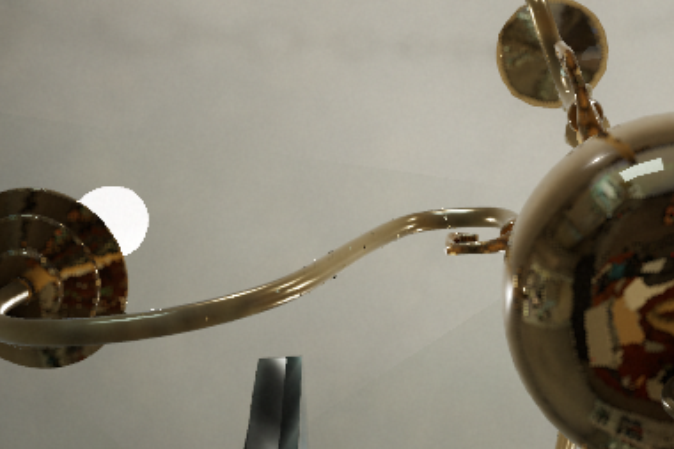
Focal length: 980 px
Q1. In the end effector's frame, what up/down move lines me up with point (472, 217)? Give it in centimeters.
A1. It's 6.2 cm down in the gripper's frame.

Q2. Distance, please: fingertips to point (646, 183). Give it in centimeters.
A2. 12.1 cm, roughly.

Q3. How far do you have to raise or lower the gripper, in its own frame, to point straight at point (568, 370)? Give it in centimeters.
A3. It's 5.3 cm down.

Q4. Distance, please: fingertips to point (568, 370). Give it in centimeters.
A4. 12.2 cm, roughly.

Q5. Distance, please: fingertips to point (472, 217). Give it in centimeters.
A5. 29.2 cm, roughly.

